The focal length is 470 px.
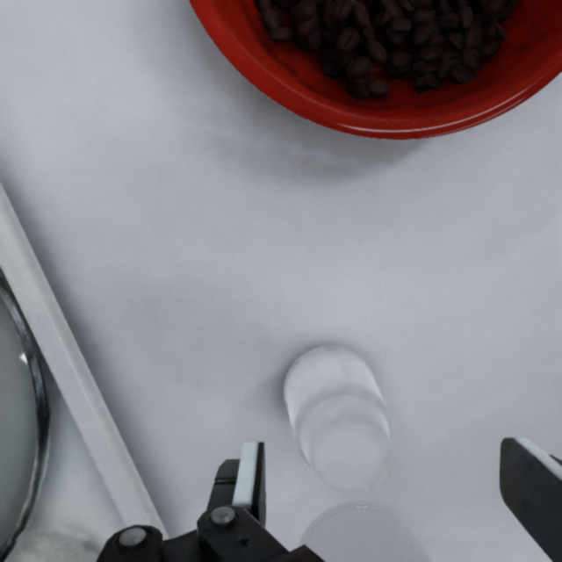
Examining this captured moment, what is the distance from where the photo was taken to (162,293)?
0.756 ft

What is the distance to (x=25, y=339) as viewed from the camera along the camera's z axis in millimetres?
216

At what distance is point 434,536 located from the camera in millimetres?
246

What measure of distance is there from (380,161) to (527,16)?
3.16 inches

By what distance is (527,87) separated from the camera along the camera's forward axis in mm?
166

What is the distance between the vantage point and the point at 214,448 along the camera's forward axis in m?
0.239

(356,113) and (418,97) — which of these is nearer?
(356,113)

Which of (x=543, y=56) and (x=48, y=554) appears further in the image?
(x=48, y=554)

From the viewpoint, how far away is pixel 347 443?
0.165 meters

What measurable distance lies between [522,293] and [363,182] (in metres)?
0.096

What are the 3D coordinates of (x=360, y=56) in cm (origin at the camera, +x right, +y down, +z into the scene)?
(3.4, -9.7, 20.3)

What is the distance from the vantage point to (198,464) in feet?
0.787

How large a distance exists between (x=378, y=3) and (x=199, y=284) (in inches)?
5.92

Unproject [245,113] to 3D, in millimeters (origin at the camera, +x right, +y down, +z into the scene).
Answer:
(-17, -79, 222)

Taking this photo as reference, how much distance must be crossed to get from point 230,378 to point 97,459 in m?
0.069

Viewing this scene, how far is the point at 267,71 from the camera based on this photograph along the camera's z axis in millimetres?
168

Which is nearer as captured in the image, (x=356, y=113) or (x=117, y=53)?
(x=356, y=113)
